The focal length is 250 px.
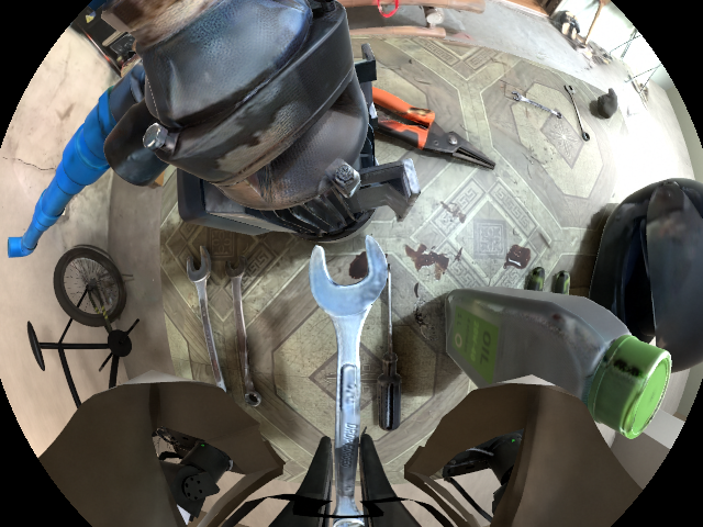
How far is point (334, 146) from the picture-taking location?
111 millimetres

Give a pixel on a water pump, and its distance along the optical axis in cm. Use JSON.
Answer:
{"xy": [302, 102], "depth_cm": 7.4}

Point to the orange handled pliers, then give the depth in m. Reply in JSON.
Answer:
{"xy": [423, 141], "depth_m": 0.276}

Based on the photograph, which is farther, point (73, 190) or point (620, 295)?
point (620, 295)

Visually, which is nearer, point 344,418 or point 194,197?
point 344,418

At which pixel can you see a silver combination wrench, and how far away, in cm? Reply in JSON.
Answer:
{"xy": [328, 293], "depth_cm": 9.2}

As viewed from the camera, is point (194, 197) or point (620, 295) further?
point (620, 295)

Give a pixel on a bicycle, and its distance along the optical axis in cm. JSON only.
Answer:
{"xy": [121, 342], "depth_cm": 92.0}

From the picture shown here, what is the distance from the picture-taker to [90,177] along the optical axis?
0.315 feet

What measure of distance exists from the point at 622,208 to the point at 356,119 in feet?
1.385

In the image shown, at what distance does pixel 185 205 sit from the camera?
138 millimetres

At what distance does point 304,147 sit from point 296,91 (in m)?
0.040

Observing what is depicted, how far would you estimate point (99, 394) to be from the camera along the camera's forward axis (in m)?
0.008

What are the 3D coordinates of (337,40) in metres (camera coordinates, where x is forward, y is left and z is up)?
(0.062, 0.005, 0.074)

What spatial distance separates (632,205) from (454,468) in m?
0.467

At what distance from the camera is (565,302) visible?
0.359 ft

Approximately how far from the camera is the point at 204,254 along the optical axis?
0.299m

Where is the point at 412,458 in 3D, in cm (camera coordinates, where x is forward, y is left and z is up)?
(1.3, -0.4, -1.2)

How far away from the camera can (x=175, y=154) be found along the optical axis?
61 mm

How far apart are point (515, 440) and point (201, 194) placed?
460mm

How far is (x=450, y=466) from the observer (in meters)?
0.259
